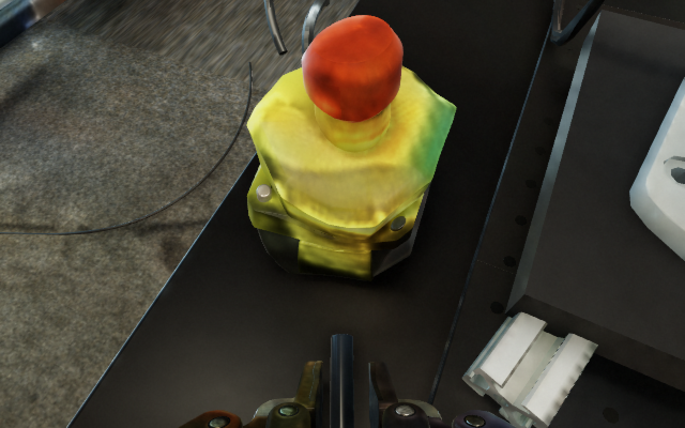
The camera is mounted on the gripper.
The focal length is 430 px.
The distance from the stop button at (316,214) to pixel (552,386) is 10.3 cm.
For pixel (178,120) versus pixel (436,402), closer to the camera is pixel (436,402).
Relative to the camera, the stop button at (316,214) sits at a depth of 16.4 cm.
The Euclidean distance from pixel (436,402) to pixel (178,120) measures 131.3 cm.
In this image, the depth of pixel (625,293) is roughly 15.0 cm.
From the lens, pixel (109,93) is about 137.2 cm away.
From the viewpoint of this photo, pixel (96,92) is 137.5 cm away.
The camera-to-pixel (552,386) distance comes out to 14.6 cm.
